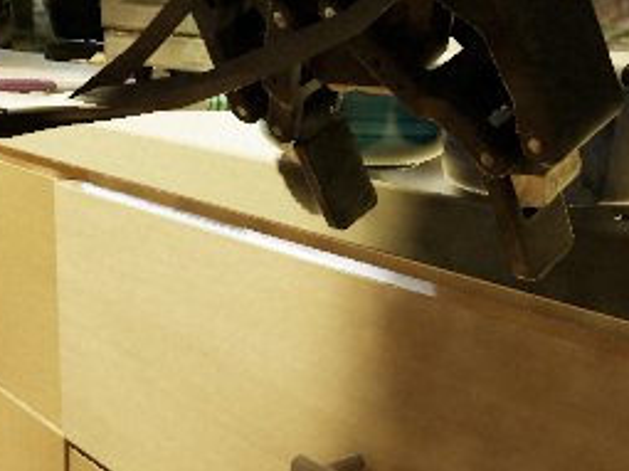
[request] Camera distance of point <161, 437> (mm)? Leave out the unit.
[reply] 587
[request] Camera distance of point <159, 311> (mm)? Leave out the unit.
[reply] 571
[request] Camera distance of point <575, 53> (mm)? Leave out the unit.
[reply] 212
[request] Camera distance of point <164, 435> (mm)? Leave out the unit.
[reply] 584
